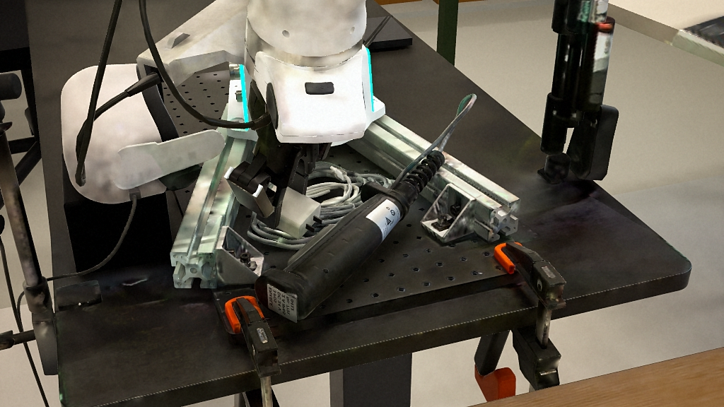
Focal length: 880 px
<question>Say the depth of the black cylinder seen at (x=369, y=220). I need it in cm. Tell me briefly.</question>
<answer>Roughly 82.3 centimetres from the viewpoint.</answer>
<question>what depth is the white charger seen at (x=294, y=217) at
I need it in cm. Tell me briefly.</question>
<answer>Around 79.6 centimetres.</answer>
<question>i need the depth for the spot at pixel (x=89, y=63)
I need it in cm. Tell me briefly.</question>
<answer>Depth: 133.5 centimetres.</answer>
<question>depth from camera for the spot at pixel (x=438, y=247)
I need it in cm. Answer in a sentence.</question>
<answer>The spot at pixel (x=438, y=247) sits about 87.2 centimetres away.</answer>
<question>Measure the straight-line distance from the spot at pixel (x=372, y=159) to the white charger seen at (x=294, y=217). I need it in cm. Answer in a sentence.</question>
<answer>The distance is about 24.6 centimetres.</answer>
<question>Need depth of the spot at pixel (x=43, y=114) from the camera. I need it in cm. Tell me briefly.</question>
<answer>Depth: 117.8 centimetres.</answer>
